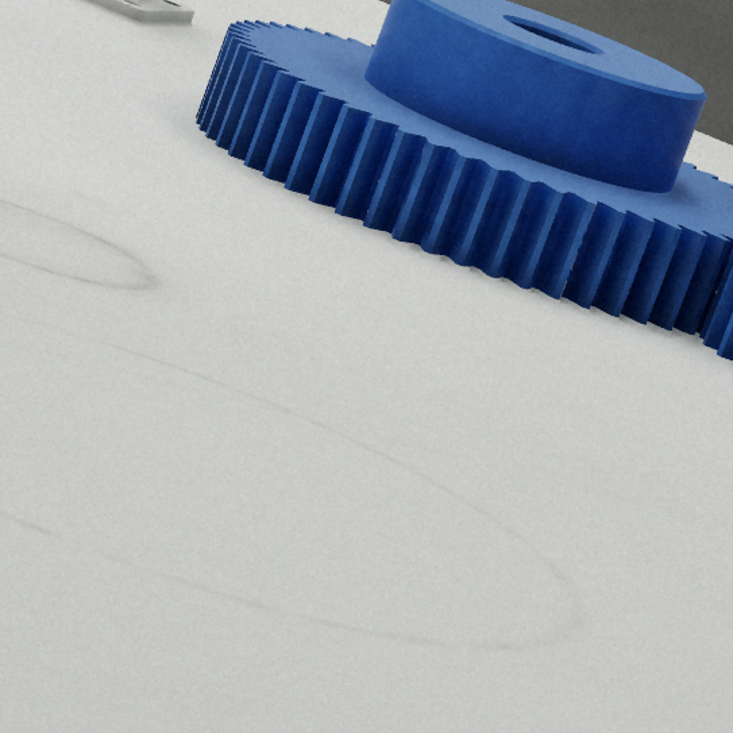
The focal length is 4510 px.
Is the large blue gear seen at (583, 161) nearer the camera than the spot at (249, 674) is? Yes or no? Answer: No.
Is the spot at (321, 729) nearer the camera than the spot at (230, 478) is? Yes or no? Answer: Yes.
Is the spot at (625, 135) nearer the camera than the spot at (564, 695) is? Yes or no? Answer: No.
